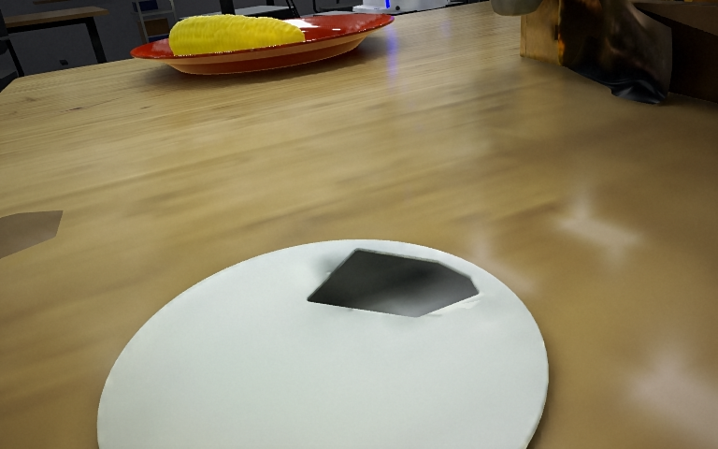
Is the surface at [144, 188] or is the red plate located at [323, 30] the farther one from the camera?
Options: the red plate located at [323, 30] | the surface at [144, 188]
the red plate located at [323, 30]
Distance of the surface at [463, 347] from camera < 20 cm?
Options: No | Yes
Yes
Checking: how far is the surface at [186, 172] from my camera right now?
Options: 11 cm | 23 cm | 5 cm | 2 cm
23 cm
